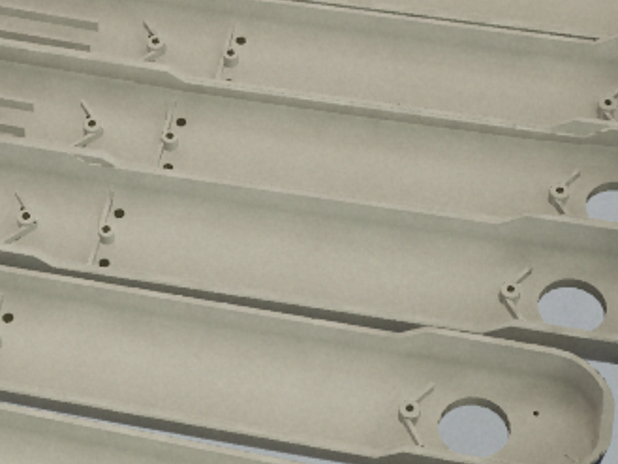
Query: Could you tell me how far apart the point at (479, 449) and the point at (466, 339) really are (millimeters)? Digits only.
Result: 22
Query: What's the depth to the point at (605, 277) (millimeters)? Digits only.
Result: 360
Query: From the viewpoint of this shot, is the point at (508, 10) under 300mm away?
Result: No
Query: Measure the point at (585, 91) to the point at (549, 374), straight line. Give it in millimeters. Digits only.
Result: 78
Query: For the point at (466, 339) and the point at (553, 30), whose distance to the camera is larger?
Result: point at (553, 30)
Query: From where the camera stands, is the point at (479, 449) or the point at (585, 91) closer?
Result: point at (479, 449)
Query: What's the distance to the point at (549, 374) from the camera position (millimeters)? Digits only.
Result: 341
